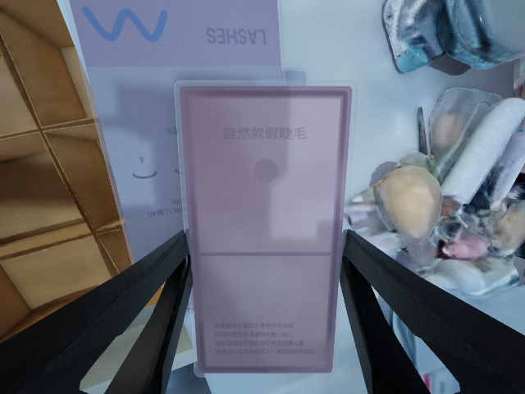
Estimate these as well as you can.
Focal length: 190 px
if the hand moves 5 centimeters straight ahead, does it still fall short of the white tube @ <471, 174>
yes
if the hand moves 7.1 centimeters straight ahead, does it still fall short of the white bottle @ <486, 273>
no
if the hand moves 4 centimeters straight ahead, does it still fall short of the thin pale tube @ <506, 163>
yes
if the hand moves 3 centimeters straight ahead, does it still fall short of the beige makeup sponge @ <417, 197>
yes
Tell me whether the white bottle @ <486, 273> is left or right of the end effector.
right
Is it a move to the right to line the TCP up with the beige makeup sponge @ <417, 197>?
yes
